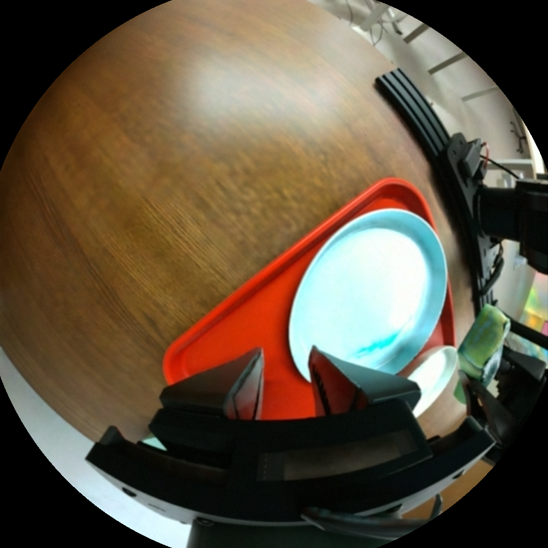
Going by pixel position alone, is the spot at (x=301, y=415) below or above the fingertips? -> Below
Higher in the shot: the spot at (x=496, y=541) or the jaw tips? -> The jaw tips
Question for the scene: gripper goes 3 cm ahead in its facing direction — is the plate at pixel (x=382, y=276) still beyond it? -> Yes
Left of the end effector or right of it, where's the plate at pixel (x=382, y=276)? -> right
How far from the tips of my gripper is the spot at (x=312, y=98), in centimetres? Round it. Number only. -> 20
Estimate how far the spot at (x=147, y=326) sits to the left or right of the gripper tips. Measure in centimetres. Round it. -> left 12
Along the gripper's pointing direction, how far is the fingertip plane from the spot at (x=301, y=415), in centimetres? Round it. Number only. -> 6
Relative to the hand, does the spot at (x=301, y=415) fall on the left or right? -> right
